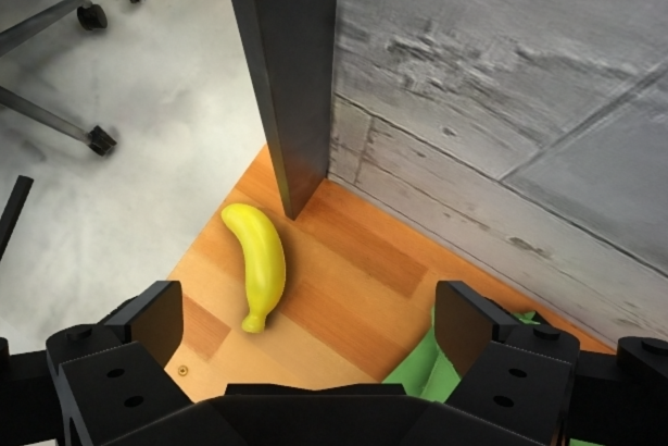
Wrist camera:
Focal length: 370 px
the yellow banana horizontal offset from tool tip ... Left by 25 mm.
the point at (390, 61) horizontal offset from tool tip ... Right by 32 mm.
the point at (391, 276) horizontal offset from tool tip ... Right by 65 mm.
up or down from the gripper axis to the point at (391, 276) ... Down.
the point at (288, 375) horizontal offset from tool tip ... Left by 12 mm.
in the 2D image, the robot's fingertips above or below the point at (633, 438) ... Above.
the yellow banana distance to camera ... 260 mm.
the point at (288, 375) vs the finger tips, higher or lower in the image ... Lower.
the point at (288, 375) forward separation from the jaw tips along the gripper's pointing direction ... 125 mm.
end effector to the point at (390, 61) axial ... 26 mm.
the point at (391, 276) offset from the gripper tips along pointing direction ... 146 mm.
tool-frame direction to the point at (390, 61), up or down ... Up.
